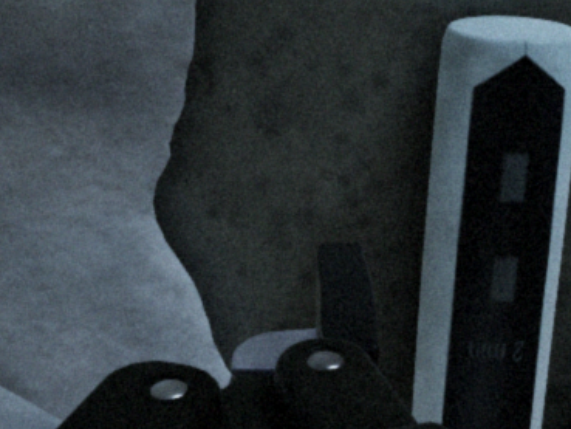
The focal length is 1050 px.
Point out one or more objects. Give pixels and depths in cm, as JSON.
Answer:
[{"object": "electric toothbrush", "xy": [514, 129], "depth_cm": 16.7}]

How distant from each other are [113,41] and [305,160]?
0.144ft

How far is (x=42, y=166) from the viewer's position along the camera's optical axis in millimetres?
167

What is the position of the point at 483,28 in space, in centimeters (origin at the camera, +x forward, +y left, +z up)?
(17.2, -3.2, 3.0)

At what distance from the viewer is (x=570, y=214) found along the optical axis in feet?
0.672

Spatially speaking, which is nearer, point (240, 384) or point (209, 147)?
point (240, 384)

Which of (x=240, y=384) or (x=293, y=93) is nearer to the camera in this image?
(x=240, y=384)

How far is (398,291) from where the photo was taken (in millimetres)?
203

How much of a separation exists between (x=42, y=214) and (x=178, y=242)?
27 millimetres

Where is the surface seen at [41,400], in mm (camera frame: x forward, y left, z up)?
(183, 42, -32)

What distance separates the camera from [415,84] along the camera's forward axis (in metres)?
0.188

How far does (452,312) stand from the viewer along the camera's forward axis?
182 millimetres

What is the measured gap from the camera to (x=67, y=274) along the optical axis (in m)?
0.177

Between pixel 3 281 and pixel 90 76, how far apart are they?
0.121 ft

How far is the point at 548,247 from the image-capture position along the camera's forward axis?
0.177m

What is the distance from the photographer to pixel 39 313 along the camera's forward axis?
177 mm

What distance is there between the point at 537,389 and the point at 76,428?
0.341 feet
